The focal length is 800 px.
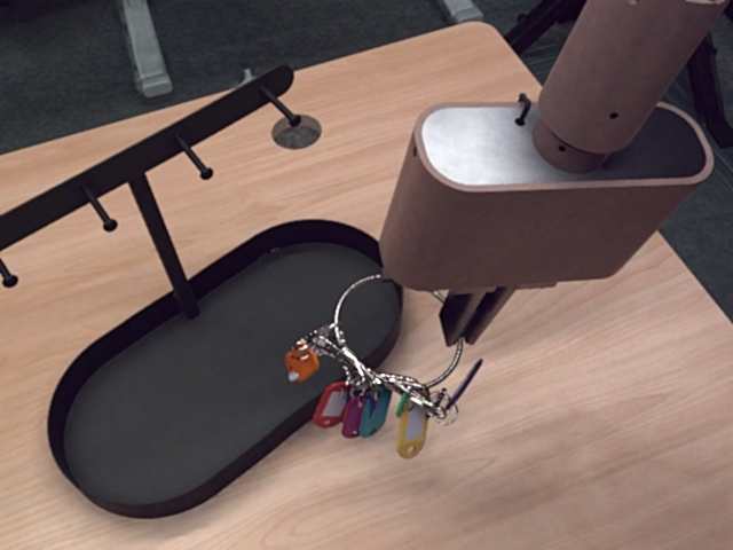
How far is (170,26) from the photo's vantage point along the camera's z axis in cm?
195.8

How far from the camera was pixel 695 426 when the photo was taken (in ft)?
1.939

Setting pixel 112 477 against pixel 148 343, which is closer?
pixel 112 477

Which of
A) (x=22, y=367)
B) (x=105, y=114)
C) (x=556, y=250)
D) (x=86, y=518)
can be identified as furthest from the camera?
(x=105, y=114)

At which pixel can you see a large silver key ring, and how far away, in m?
(415, 417), 0.518 m

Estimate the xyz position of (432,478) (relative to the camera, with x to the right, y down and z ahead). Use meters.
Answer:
(0.047, 0.145, 0.575)

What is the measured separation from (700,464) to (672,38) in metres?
0.376

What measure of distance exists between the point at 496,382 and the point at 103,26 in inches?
66.46

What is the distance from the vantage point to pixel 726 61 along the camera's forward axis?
1807 mm

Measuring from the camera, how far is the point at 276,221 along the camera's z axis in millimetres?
723

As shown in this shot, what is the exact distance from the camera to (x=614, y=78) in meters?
0.318

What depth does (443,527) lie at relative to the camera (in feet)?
1.818

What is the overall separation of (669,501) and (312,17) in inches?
64.58

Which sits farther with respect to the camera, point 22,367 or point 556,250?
point 22,367

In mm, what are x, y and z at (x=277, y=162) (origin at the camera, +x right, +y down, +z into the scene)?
(-85, -108, 767)

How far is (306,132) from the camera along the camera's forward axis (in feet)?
2.668

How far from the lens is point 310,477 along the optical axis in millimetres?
579

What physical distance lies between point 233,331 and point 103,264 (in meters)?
0.142

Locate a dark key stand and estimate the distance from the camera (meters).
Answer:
(154, 421), 0.608 meters
